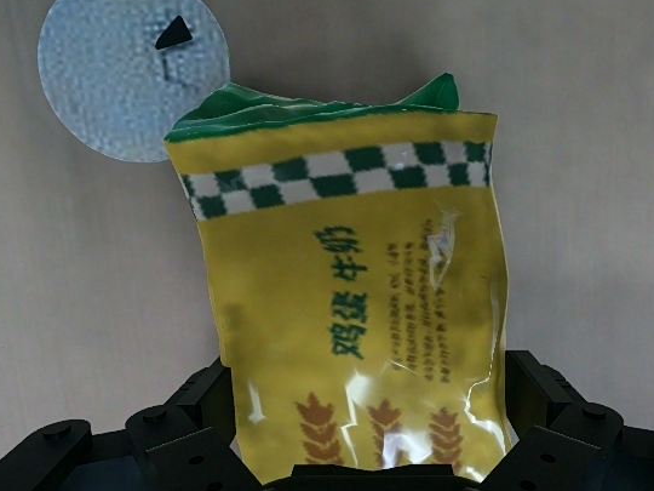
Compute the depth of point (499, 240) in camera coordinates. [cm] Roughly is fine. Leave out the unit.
11
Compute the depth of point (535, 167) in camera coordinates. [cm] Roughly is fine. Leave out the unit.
18
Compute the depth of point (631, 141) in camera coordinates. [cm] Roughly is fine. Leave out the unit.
18
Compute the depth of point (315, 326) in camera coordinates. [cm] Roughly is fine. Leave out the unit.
12
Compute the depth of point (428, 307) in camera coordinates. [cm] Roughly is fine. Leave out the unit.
12
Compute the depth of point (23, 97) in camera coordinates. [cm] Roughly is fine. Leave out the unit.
19
